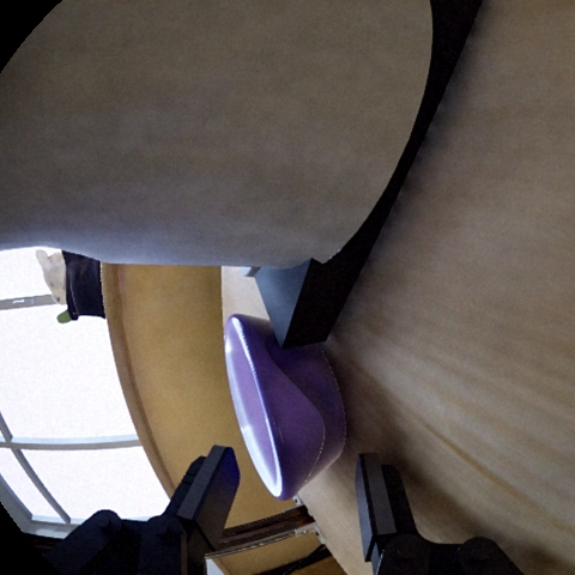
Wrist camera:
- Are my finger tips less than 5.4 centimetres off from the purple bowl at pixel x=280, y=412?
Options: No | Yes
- Yes
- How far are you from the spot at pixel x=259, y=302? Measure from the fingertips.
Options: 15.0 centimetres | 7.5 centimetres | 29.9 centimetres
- 15.0 centimetres
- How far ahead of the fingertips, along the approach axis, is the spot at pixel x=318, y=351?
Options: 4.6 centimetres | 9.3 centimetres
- 4.6 centimetres
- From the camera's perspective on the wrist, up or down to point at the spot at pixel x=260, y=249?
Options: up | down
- up
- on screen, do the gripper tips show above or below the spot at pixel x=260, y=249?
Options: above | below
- below
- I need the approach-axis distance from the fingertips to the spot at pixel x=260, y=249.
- 0.6 centimetres
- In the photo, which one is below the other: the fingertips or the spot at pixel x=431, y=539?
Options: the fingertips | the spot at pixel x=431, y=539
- the spot at pixel x=431, y=539
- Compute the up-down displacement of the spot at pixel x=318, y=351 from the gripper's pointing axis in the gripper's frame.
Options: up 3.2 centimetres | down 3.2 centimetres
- up 3.2 centimetres
